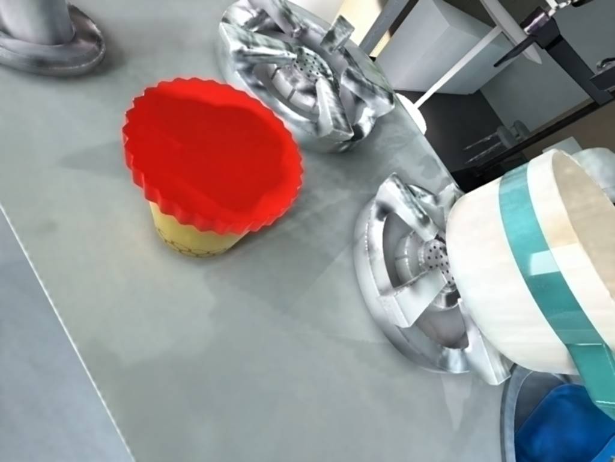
Q: The surface at (76, 119) from the surface at (177, 99), distance? Answer in m. Digits only.
A: 0.074
Q: So how far away from us is the surface at (8, 30) in this picture? Answer in m. Digits only.
A: 0.101
Q: Check if the surface at (76, 119) is closer to camera than the surface at (177, 99). Answer yes or no.
A: no
Q: I need the actual distance from the surface at (331, 145) to the surface at (176, 205), not the on-screen one. Answer in m. Digits only.
A: 0.132
Q: depth from camera for the surface at (204, 210)
Answer in m. Digits only.
A: 0.063
Q: Compute the depth of the surface at (176, 205) in camera coordinates. Answer in m. Digits only.
A: 0.061
